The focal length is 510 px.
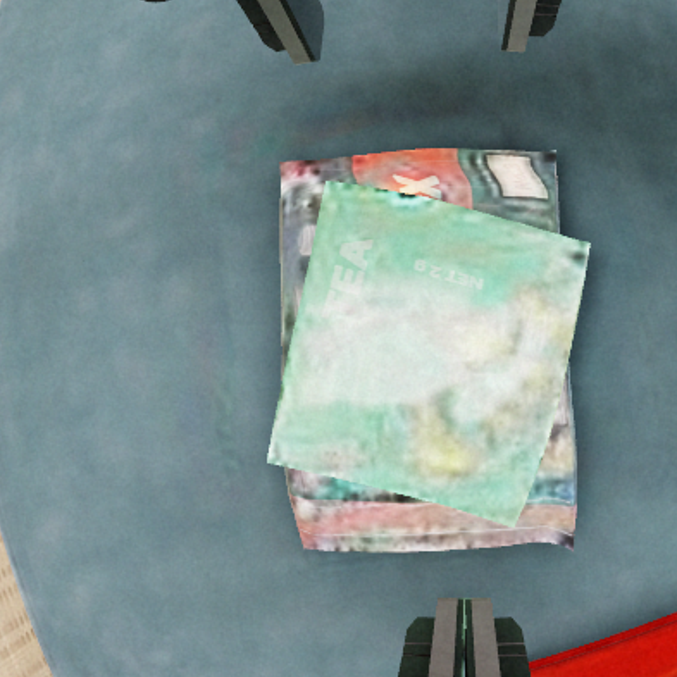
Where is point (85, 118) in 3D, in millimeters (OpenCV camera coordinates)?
(-131, -115, 228)

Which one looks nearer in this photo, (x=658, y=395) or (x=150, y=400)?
(x=658, y=395)

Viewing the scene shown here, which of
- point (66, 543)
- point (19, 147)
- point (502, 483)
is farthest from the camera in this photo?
point (19, 147)

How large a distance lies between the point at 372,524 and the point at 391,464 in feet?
0.09

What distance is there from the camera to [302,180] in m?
0.19

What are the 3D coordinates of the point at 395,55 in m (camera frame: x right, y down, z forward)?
(0.016, -0.118, 0.193)

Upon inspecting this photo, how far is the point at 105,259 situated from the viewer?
0.22 metres

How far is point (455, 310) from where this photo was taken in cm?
16.0

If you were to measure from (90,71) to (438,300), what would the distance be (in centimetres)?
22.4

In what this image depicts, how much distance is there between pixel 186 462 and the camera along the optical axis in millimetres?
201

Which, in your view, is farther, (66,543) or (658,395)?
(66,543)

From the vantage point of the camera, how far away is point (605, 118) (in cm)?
17.3

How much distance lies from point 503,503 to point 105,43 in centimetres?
29.1

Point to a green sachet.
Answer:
[407,285]

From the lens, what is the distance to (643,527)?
0.16 meters

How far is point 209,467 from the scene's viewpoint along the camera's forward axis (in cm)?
19.9

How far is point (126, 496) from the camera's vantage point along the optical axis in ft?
0.68

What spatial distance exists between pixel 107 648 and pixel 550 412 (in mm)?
235
